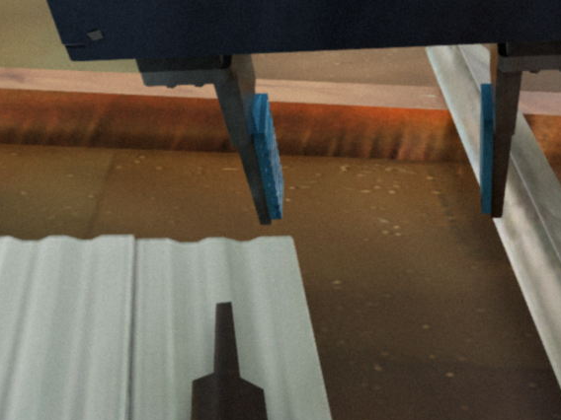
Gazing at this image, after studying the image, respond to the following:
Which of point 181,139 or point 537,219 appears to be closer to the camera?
point 537,219

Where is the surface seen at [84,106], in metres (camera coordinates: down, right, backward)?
(-0.061, -0.116, -0.777)

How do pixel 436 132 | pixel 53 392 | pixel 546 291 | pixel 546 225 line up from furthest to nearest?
pixel 436 132, pixel 546 225, pixel 546 291, pixel 53 392

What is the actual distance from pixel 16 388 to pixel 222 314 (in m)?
0.09

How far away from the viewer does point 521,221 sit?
61.3cm

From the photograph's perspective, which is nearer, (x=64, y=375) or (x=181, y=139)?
(x=64, y=375)

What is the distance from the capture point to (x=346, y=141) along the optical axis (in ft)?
2.58

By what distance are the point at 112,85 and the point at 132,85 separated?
12 mm

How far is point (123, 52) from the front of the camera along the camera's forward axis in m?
0.35

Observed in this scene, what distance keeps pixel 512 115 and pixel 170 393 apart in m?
0.16

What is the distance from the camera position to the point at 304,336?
503 millimetres

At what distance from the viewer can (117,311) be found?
0.51 metres

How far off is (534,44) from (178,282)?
23.8 cm

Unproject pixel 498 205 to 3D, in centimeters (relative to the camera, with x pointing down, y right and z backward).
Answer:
(-0.1, 7.1, -42.5)

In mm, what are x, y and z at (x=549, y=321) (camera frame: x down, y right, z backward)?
(46, 111, -542)

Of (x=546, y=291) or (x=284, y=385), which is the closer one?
(x=284, y=385)

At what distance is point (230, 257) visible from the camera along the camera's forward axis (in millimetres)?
565

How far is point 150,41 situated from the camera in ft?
1.15

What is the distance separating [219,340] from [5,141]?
0.34 metres

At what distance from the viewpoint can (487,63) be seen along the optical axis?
0.83 meters

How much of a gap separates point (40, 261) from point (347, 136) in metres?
0.28

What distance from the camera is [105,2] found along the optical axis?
1.108ft

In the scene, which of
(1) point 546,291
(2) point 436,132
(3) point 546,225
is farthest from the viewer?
(2) point 436,132
